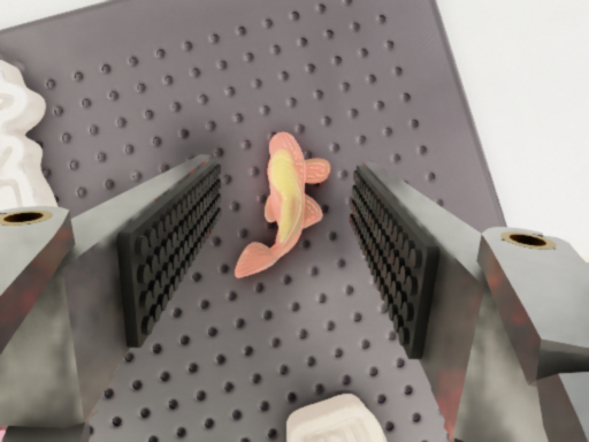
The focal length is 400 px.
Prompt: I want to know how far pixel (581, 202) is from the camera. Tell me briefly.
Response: About 19.1 centimetres from the camera.

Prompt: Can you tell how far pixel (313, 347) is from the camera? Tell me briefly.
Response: I'd estimate 18.2 centimetres.

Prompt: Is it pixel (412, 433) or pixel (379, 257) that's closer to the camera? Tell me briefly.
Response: I'd say pixel (379, 257).

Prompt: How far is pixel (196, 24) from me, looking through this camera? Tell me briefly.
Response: Maybe 18.5 centimetres.

